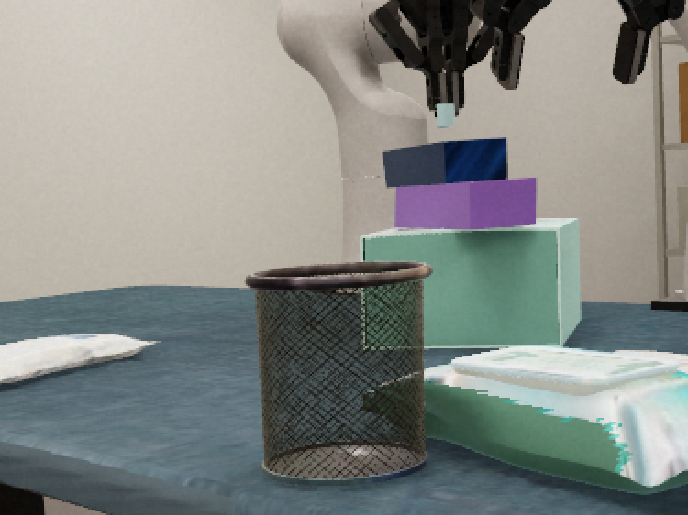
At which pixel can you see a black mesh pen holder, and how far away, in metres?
[345,338], 0.538 metres

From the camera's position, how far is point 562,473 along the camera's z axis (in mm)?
520

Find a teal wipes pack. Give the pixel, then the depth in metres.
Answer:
(584, 437), 0.511 metres

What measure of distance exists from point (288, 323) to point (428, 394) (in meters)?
0.093

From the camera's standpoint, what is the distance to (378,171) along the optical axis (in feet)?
4.672

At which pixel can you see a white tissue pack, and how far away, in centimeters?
(8, 360), 90.4 centimeters

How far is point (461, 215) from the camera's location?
93.1cm

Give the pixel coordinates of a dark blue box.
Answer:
(468, 156)

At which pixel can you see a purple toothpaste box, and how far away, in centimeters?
(433,202), 99.0 centimeters

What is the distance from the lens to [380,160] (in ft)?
4.667

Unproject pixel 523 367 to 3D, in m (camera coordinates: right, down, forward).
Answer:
(0.086, 0.053, 0.565)

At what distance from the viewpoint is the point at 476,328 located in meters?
0.952

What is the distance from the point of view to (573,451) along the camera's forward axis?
51.2cm

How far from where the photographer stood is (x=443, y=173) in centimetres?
96.4

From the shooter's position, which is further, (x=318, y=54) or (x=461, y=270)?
(x=318, y=54)

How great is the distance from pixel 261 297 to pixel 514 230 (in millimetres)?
418

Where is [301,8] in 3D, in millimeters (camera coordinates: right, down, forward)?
(-51, -301, 1444)

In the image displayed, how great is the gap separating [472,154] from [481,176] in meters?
0.020

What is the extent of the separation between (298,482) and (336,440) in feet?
0.093

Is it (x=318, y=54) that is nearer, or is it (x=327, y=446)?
(x=327, y=446)

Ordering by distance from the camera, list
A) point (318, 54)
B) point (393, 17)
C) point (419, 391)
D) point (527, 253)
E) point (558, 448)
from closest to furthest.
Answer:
1. point (558, 448)
2. point (419, 391)
3. point (527, 253)
4. point (393, 17)
5. point (318, 54)

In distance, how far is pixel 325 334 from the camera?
0.538 meters
